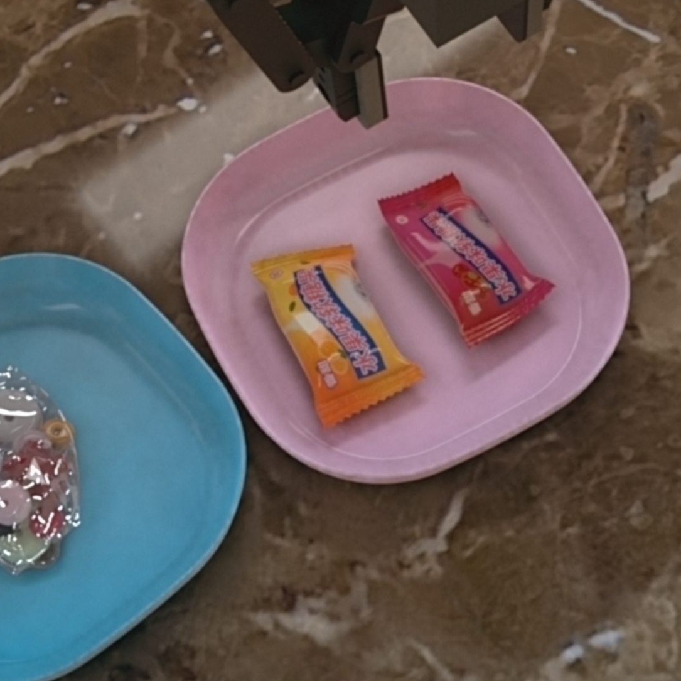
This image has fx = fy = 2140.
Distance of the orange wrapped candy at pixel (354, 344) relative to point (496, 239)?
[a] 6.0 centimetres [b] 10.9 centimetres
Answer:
a
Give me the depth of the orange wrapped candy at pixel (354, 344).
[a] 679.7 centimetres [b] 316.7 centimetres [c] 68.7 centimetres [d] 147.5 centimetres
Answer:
c
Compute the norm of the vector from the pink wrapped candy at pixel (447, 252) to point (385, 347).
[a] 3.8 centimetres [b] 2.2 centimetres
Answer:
a
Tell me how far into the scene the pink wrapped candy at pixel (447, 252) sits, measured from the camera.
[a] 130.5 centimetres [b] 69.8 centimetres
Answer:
b
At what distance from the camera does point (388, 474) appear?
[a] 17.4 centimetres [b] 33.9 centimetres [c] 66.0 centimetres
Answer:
c
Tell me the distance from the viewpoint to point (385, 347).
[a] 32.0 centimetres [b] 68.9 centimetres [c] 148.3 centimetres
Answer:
b
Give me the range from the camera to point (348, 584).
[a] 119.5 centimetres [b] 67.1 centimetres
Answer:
b
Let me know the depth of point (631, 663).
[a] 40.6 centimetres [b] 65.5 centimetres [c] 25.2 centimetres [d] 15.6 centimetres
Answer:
b
